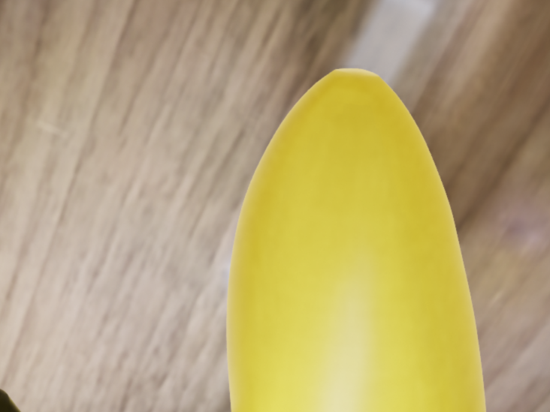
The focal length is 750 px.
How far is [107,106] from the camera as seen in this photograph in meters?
0.15

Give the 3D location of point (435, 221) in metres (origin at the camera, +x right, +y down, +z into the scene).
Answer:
(0.017, 0.002, 0.079)

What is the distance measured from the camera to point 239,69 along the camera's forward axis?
140 mm

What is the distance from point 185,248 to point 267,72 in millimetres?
43

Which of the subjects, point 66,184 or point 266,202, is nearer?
point 266,202

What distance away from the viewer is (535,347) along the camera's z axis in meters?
0.16

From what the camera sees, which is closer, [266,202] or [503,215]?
[266,202]

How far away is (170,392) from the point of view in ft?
0.58

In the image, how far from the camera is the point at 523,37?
0.429 ft

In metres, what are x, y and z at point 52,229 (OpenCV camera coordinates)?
(-0.047, 0.005, 0.162)

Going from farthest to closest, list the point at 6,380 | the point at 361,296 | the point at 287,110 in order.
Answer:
1. the point at 6,380
2. the point at 287,110
3. the point at 361,296

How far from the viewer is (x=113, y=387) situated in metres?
0.18

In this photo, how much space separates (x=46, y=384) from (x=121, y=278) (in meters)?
0.04

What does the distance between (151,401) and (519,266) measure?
89mm

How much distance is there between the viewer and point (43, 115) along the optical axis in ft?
0.49

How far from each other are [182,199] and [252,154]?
1.8cm

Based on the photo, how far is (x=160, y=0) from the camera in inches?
5.38

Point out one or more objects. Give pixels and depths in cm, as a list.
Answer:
- banana [366,207]: 7.4 cm
